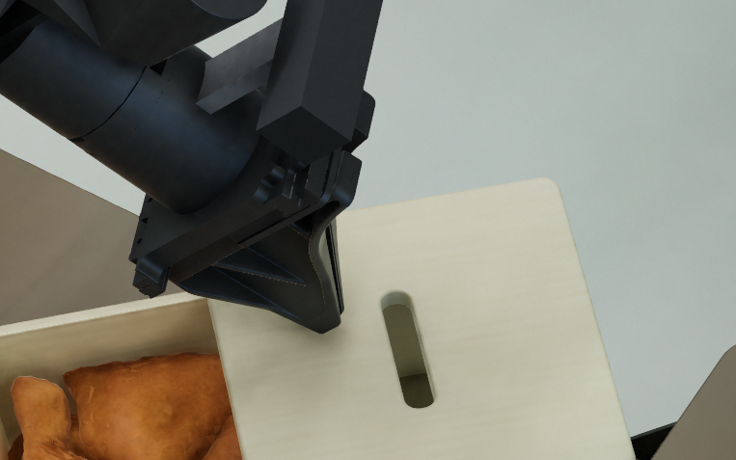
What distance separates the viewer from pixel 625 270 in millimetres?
2963

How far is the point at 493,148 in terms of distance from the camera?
118.96 inches

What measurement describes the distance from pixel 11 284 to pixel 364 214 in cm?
19.5

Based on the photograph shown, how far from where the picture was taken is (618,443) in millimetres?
1895

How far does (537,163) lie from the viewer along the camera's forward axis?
9.889 feet

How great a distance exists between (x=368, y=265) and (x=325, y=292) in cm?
5.4

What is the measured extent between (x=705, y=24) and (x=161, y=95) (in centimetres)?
130.6

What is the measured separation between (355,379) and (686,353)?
3.369 ft

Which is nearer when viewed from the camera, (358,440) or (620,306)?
(358,440)

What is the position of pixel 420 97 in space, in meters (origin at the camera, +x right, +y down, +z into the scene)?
(0.033, -0.083, 3.047)

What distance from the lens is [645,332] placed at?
9.630ft

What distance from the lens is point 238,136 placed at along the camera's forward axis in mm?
1826

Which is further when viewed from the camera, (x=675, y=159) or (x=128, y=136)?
(x=675, y=159)

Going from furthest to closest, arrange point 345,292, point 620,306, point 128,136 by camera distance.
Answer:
point 620,306, point 345,292, point 128,136

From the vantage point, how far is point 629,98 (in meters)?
3.043

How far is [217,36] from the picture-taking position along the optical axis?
10.107ft

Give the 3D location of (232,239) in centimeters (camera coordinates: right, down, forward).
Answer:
(-5.1, 0.4, 184.2)

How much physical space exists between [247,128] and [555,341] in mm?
175

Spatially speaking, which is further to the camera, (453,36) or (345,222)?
(453,36)

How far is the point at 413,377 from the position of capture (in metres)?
2.040

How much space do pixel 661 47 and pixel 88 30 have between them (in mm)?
1336

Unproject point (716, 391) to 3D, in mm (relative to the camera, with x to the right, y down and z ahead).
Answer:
(136, 63, 1892)

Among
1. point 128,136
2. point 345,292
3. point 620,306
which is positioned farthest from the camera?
point 620,306
